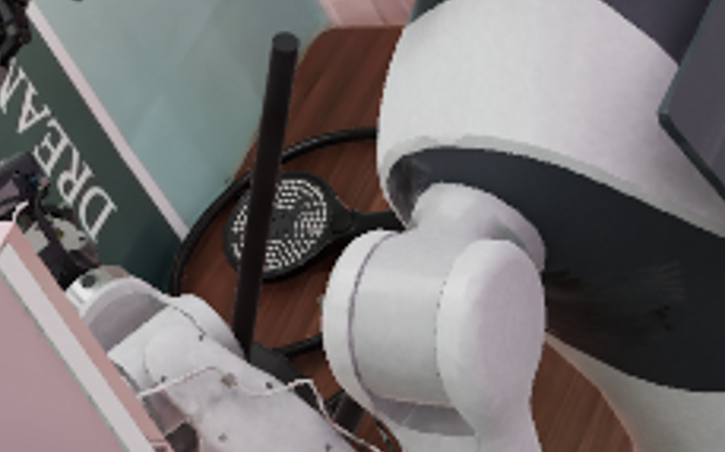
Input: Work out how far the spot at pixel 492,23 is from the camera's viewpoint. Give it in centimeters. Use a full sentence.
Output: From the viewpoint of this photo, the spot at pixel 492,23 is 173 centimeters away.
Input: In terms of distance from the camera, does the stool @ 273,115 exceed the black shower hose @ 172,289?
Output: no
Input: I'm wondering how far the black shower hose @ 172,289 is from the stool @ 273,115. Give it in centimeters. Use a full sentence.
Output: The real-world distance between the stool @ 273,115 and the black shower hose @ 172,289 is approximately 60 centimeters.
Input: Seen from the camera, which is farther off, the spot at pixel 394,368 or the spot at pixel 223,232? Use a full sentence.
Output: Comparing the spot at pixel 394,368 with the spot at pixel 223,232, the object at greater depth is the spot at pixel 223,232.
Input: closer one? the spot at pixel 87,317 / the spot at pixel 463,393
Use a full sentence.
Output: Checking the spot at pixel 87,317 against the spot at pixel 463,393, the one with less depth is the spot at pixel 463,393.
